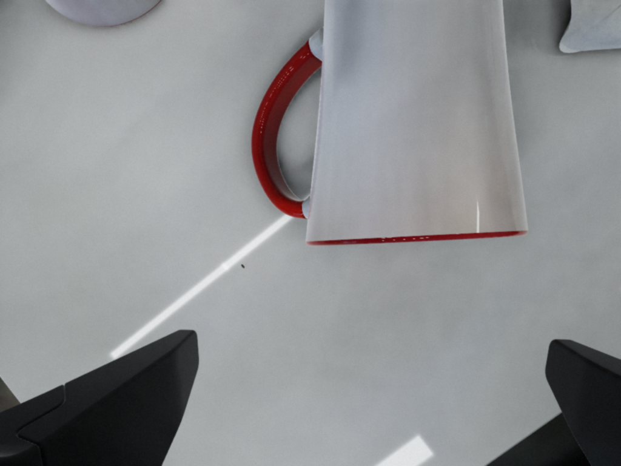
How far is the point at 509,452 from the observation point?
257 millimetres

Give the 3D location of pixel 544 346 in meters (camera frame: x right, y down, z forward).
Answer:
(0.123, 0.060, 0.225)

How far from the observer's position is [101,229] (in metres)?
0.239

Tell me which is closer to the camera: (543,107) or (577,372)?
(577,372)

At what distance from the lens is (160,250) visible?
9.34 inches

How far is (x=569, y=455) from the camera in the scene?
0.252 metres

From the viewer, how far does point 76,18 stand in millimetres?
228

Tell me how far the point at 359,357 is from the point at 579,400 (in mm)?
148

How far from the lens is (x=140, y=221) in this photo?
9.34 inches

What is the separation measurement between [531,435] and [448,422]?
6.5cm

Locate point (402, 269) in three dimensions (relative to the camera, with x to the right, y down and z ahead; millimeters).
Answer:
(49, 20, 228)

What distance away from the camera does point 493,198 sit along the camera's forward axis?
0.145 meters

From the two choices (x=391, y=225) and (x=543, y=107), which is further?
(x=543, y=107)

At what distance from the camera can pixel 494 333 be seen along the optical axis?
227 mm

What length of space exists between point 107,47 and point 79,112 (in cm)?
3.9

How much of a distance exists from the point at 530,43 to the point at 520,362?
16.6 cm

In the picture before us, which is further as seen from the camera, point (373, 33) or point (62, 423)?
point (373, 33)

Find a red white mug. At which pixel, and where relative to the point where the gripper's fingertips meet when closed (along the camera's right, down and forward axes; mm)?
[413, 105], offset (20, -74, 40)
